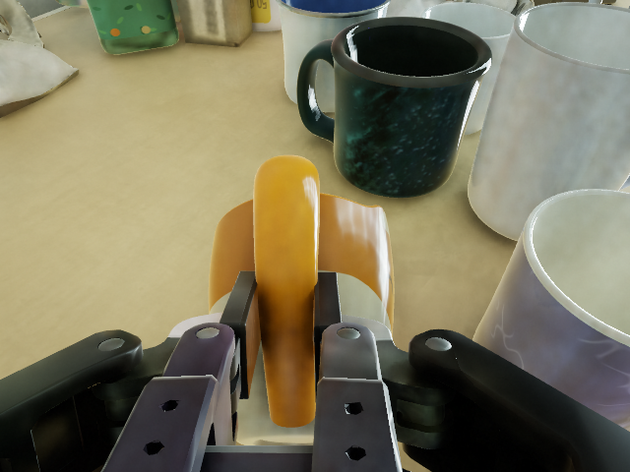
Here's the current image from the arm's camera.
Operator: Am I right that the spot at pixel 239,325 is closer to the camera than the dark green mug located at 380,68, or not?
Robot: yep
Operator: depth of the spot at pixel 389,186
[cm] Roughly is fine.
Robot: 31
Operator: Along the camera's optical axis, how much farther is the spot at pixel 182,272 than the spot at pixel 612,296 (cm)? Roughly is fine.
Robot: 6
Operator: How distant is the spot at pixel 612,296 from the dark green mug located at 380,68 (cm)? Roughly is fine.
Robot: 22
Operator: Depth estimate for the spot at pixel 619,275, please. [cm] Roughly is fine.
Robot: 20
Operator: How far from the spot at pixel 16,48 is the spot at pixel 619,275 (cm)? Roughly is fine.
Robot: 51
